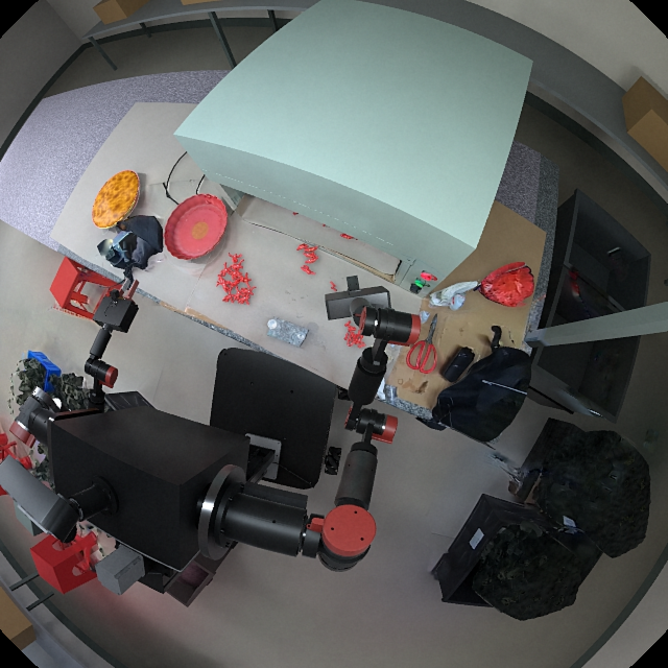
Does the spot at pixel column 366, row 358 appear closer to the camera than the red plastic bag near column 516, row 284 in this picture? Yes or no?
Yes.
Where along the depth axis is the black bag near column 487, row 383, counting from the camera?
Approximately 0.793 metres.
What's the camera depth reading for the red round dish near column 197, row 214?
Approximately 0.978 metres.
